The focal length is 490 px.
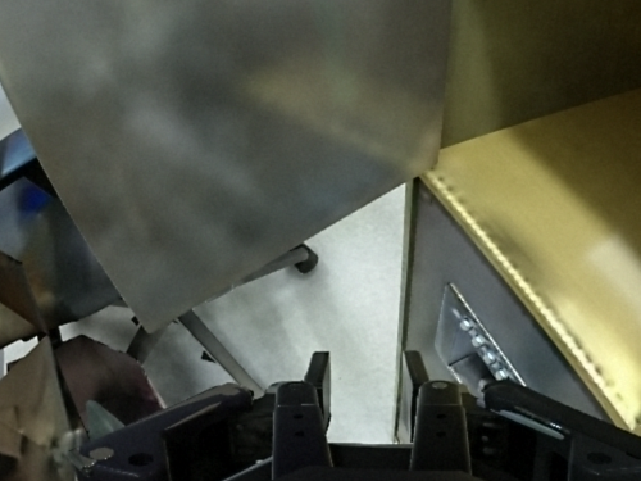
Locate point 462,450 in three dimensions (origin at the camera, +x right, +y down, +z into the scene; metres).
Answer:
(0.028, 0.042, 0.090)

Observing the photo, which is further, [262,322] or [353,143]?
[262,322]

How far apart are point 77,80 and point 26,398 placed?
0.479 metres

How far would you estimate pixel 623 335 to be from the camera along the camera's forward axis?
0.862 feet

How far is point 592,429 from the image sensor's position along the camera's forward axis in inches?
3.90

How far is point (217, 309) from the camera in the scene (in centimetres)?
121.6

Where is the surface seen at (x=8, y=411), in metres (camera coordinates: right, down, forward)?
(-0.379, 0.200, 0.488)

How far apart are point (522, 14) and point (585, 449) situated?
0.328m

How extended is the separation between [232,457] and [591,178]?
1.146 ft

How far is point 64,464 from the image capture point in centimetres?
44.4

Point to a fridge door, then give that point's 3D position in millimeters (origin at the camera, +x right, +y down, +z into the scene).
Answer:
(146, 58), at (-75, -77, 192)

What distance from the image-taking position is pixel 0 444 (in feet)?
1.526

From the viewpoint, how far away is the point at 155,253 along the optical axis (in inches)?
10.27

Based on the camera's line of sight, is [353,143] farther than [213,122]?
Yes

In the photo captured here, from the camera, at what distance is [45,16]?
15.4cm

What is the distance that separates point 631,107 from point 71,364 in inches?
40.01

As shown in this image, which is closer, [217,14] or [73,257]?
[217,14]

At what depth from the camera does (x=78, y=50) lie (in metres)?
0.172
